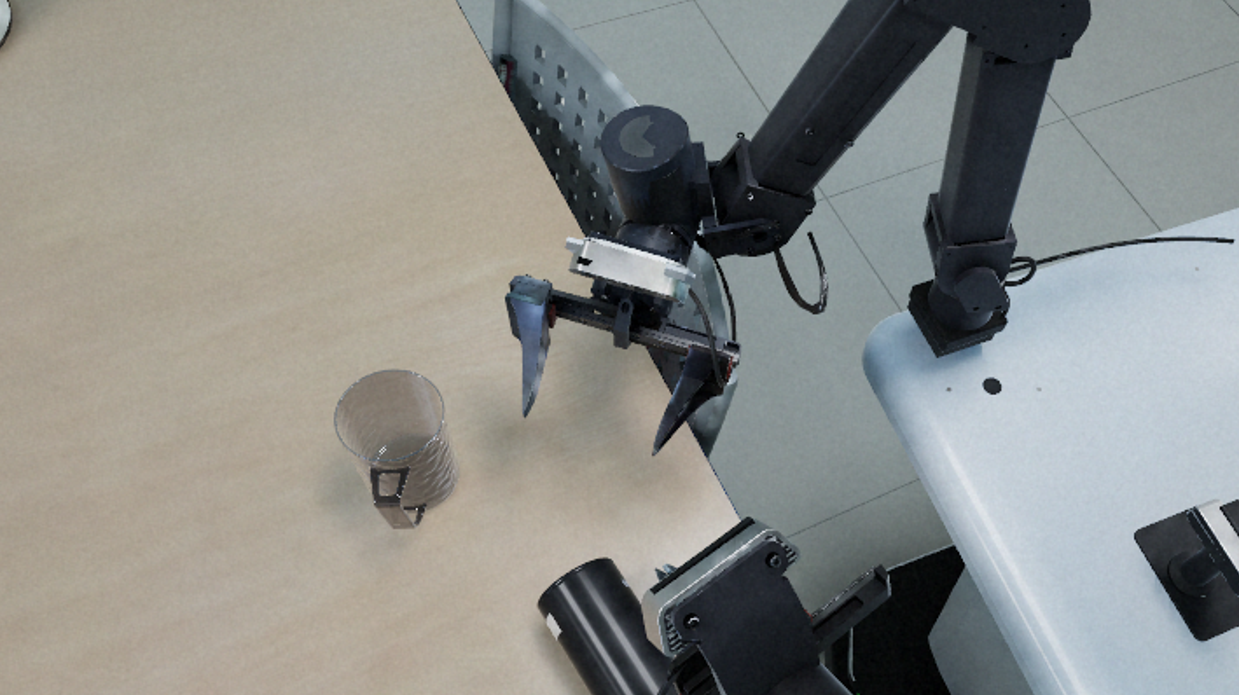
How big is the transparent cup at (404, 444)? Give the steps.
True size: about 11.8 cm
Opposite edges: (367, 375), (438, 506)
Size in pixels = sqrt((438 - 367)^2 + (506 - 375)^2) = 149 px
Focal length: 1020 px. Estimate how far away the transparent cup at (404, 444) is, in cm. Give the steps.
Distance from the camera = focal length * true size / size in pixels = 1020 * 11.8 / 149 = 80.8 cm
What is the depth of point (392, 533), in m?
0.801
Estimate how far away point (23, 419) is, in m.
0.810
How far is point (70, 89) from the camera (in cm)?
97.0
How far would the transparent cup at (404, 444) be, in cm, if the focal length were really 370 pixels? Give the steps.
Distance from the camera = focal length * true size / size in pixels = 370 * 11.8 / 149 = 29.3 cm
